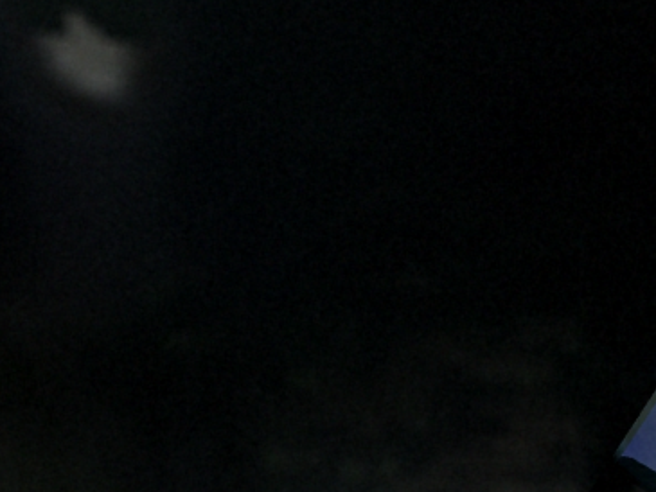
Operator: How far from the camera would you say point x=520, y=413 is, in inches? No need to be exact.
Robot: Depth: 4 inches.
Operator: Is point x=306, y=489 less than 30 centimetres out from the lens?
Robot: yes
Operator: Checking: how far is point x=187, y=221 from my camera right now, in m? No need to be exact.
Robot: Somewhere near 0.08 metres.
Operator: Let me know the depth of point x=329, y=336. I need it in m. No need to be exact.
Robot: Depth: 0.09 metres.
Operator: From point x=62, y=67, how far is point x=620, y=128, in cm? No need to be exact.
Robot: ~4 centimetres
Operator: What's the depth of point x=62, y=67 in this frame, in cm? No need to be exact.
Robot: I'd estimate 7 centimetres.
